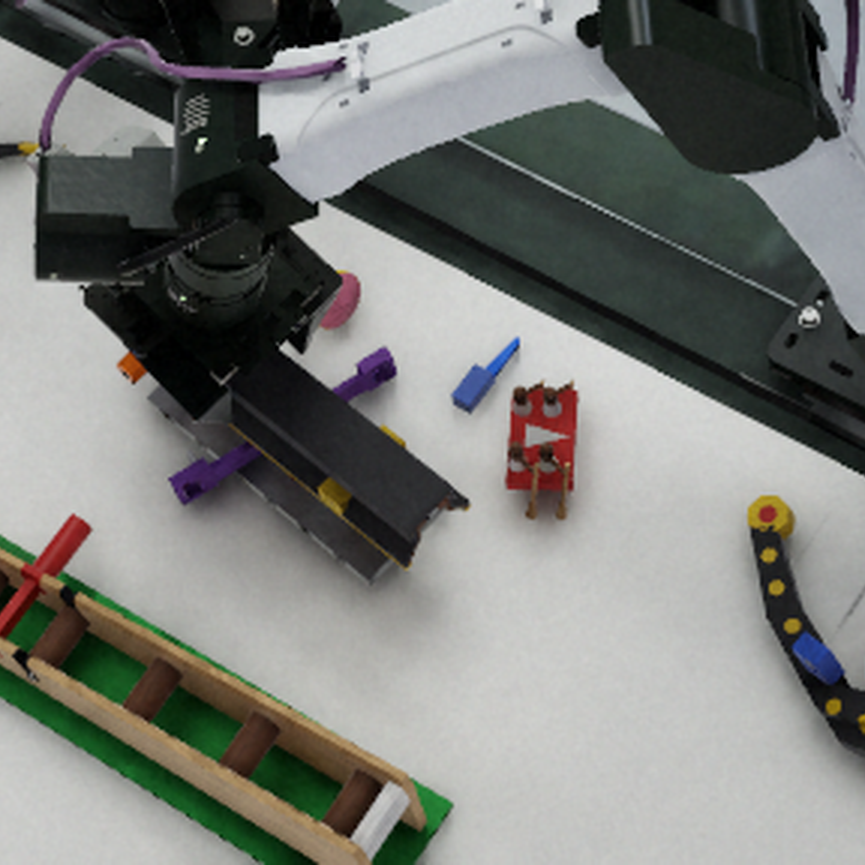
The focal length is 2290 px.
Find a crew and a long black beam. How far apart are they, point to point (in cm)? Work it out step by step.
Crew: at (548, 452), depth ≈ 136.1 cm
Long black beam: at (406, 482), depth ≈ 132.1 cm
Difference across the image ≈ 8.9 cm
Depth difference = 136.1 − 132.1 = 4.0 cm
Total distance = √(difference across the image² + depth difference²) = √(8.9² + 4.0²) = 9.8 cm
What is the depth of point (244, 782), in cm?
127.2
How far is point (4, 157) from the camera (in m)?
1.60
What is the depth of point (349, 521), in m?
1.35
